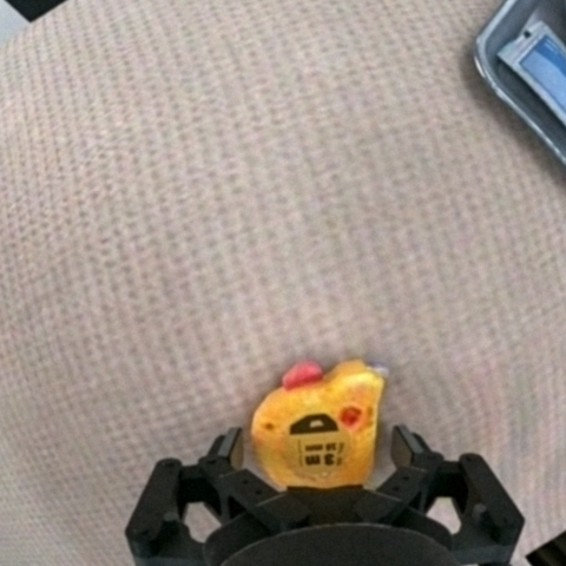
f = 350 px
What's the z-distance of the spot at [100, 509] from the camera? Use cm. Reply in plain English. In this image, the depth of the spot at [100, 509] is roughly 21.2 centimeters.
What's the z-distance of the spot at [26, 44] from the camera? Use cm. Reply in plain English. In this image, the depth of the spot at [26, 44] is roughly 20.2 centimeters.
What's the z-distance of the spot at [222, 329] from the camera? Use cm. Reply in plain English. In this image, the depth of the spot at [222, 329] is roughly 20.3 centimeters.
